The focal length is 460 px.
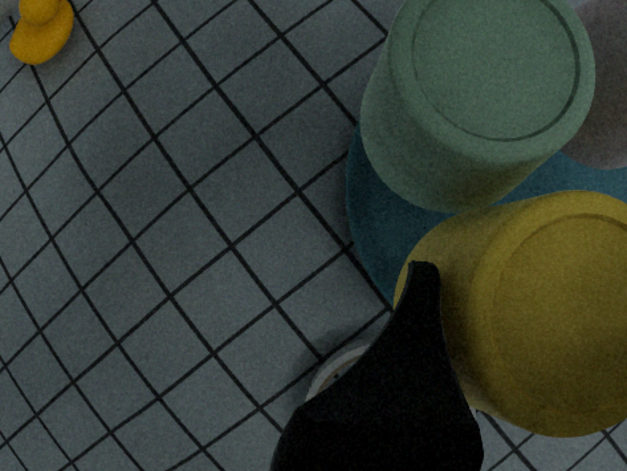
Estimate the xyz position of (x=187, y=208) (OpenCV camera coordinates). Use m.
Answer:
(-0.071, -0.014, 0.252)

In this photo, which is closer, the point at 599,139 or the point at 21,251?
the point at 599,139

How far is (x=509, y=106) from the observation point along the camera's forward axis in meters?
0.100

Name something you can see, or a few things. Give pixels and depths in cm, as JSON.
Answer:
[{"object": "yellow rubber duck", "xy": [55, 23], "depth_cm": 24.3}, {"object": "green cup", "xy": [480, 33], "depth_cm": 10.0}]

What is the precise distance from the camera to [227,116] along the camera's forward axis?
0.250 meters

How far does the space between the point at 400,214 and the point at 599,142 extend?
109 mm

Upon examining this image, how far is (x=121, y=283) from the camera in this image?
0.839 feet

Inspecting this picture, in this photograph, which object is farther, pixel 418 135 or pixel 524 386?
pixel 418 135

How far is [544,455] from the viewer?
23.1 centimetres

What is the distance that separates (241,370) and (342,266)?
0.267 feet

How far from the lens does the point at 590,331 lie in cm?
8.4

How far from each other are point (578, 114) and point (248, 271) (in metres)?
0.188

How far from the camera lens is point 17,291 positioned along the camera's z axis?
0.264 meters

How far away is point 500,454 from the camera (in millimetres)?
234

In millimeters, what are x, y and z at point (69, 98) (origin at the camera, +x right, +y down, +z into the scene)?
(-160, -83, 261)

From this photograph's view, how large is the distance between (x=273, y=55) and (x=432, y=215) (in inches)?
4.98

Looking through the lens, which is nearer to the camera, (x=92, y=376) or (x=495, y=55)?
(x=495, y=55)

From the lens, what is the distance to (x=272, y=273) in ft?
0.809
